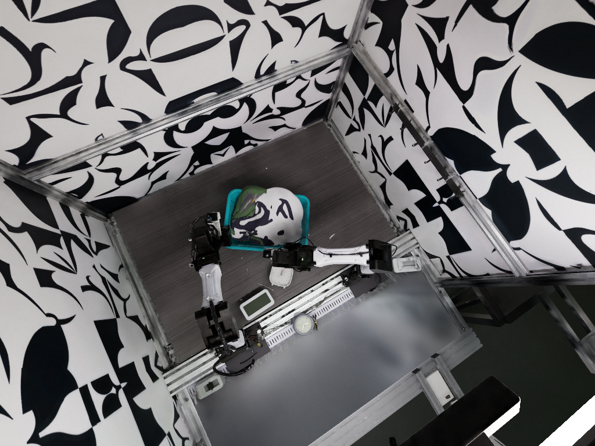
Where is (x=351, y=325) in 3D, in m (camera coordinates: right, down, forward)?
(0.238, 0.449, 1.216)

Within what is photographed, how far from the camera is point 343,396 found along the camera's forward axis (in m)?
1.140

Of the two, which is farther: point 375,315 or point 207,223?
point 375,315

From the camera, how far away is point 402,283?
4.223 feet

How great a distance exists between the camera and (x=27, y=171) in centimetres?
84.1

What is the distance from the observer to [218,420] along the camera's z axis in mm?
1074

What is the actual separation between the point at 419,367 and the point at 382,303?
0.305 m

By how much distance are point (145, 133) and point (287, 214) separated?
0.595 metres

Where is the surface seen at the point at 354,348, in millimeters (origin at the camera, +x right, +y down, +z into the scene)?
(243, 538, 1193)

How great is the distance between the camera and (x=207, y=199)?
1292 mm

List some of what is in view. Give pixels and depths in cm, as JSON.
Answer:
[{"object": "white digital timer", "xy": [257, 306], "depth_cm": 114.4}, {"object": "white patterned cloth", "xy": [285, 216], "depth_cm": 118.0}, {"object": "green patterned cloth", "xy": [244, 201], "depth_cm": 119.2}, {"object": "round grey clock", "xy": [306, 325], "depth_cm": 115.6}]

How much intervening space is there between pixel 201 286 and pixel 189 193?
1.404ft

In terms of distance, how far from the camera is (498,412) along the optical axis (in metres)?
0.315

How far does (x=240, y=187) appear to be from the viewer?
1.324 m

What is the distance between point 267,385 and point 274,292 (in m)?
0.365

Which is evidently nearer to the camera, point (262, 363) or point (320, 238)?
point (262, 363)

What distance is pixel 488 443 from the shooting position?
11.77 inches

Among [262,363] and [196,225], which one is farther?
[196,225]
